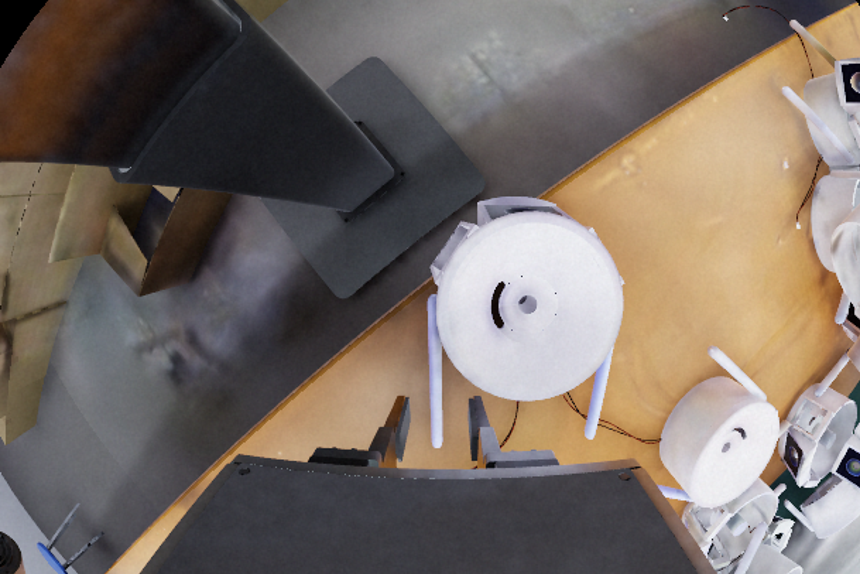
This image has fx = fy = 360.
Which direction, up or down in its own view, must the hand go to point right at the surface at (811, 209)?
It has to go up to point at the surface at (811, 209).
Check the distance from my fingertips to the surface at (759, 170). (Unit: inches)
The gap is 12.1 inches.
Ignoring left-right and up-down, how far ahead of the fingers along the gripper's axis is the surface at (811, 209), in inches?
1.5 inches or so.
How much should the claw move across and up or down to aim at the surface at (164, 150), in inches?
Go 8.3 inches left and 7.1 inches up.
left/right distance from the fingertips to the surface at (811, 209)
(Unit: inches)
Roughly 13.2 inches right.
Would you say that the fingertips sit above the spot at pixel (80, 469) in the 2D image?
Yes.
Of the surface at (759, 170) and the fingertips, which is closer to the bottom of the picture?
The fingertips are closer to the bottom edge than the surface at (759, 170).
